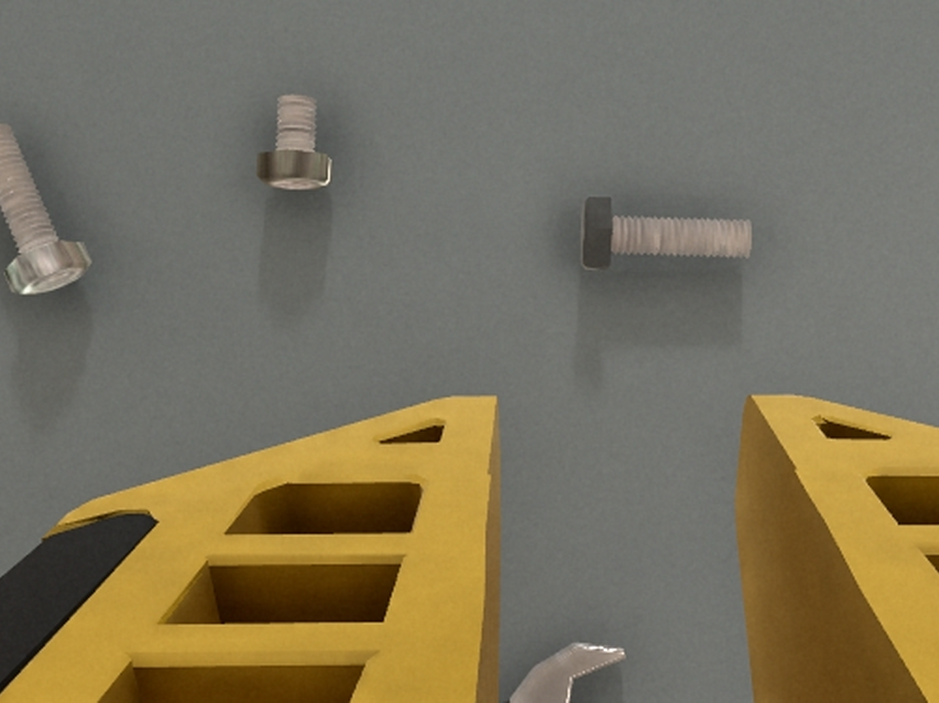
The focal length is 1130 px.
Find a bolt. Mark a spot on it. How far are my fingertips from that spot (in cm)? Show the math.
Where the fingertips would meet: pixel (620, 436), depth: about 9.8 cm
Bolt: pixel (724, 233), depth: about 16.7 cm
Ahead = object depth - fingertip depth = 16.7 - 9.8 = 6.9 cm
Right of the fingertips: about 2.0 cm
Down from the fingertips: about -1.9 cm
Straight-line distance = sqrt(ahead^2 + right^2 + down^2) = sqrt(6.9^2 + 2.0^2 + (-1.9)^2) = 7.4 cm
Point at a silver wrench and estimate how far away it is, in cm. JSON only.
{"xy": [581, 660], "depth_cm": 16.2}
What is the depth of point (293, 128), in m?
0.17
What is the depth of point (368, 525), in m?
0.08
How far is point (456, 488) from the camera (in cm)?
7.1
